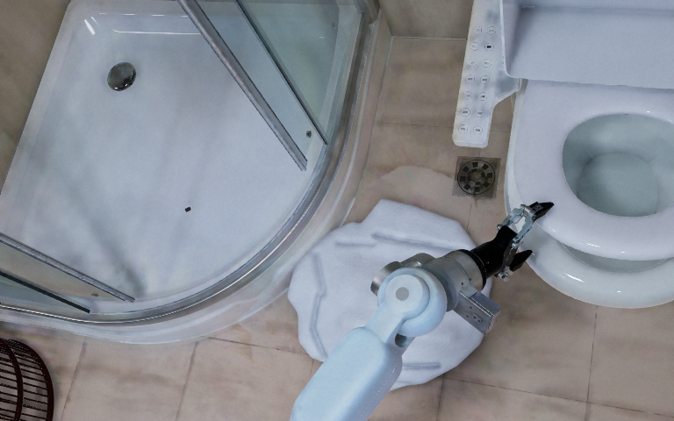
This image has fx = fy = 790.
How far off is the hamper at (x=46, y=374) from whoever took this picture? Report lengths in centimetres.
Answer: 196 centimeters
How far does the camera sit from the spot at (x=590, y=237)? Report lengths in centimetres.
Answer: 117 centimeters
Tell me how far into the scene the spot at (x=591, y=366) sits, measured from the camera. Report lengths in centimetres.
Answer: 166 centimeters
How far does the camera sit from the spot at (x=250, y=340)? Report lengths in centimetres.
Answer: 187 centimeters
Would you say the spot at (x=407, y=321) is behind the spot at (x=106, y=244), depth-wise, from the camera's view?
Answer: no
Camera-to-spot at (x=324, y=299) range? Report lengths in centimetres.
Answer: 178 centimeters
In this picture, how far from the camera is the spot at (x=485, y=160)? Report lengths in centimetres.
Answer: 188 centimeters
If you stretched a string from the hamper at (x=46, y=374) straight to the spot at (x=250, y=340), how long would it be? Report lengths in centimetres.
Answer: 54 centimeters
